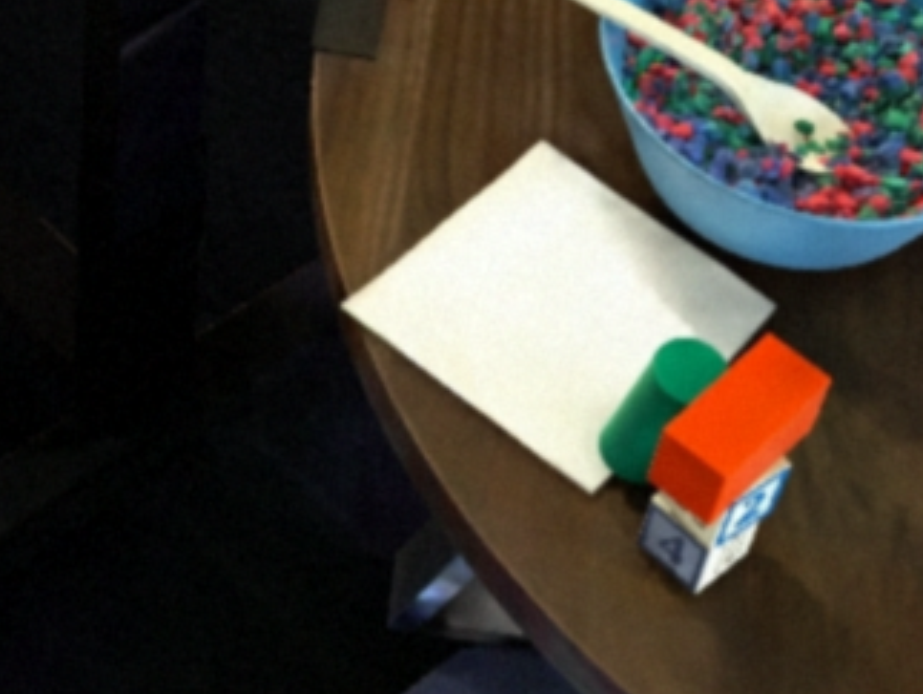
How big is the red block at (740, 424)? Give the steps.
Actual size ~ 6.5 cm
Endpoints: (670, 495), (805, 361)
Size in the image = sqrt((805 - 670)**2 + (495 - 361)**2) = 190 px
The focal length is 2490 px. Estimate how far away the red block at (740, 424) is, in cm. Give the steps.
Depth = focal length * actual size / size in the image = 2490 * 6.5 / 190 = 85.2 cm
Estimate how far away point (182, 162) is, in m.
1.802
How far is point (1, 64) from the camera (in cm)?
240.9
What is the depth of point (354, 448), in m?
2.199
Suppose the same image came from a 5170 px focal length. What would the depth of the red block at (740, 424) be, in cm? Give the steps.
Depth = focal length * actual size / size in the image = 5170 * 6.5 / 190 = 176.9 cm
